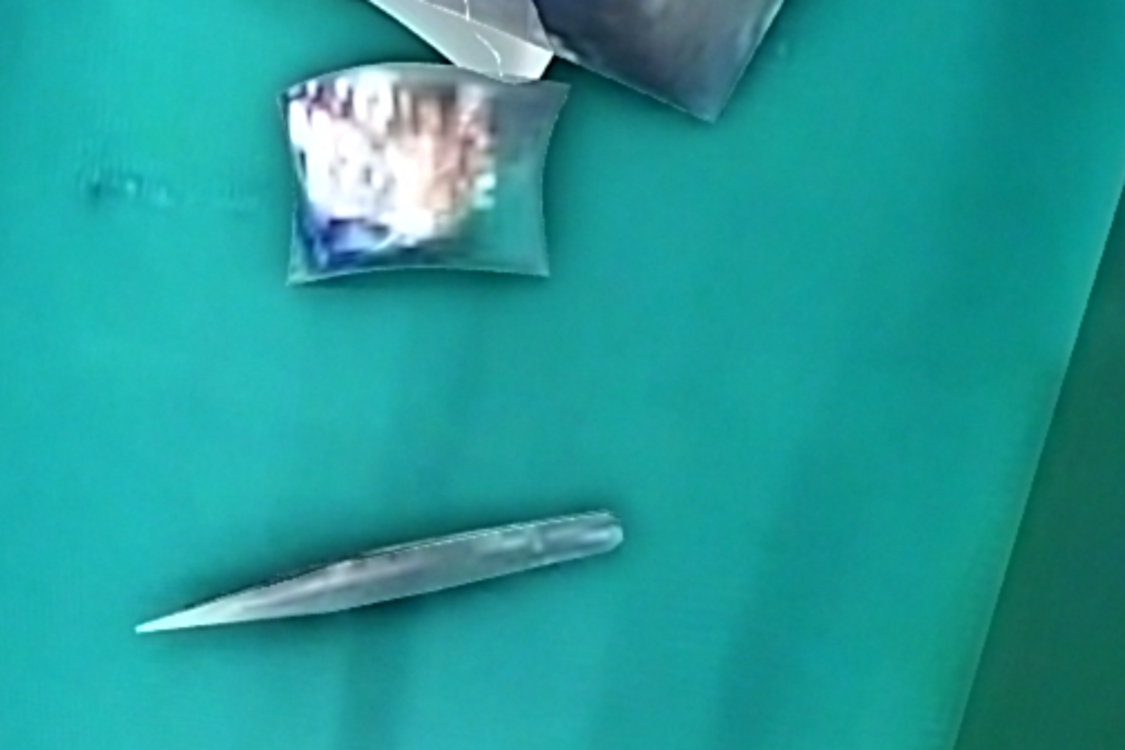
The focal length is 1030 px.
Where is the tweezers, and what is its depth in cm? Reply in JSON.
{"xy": [474, 561], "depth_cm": 20.7}
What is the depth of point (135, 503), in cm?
21.3
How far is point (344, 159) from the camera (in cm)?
18.8
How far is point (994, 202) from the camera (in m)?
0.20
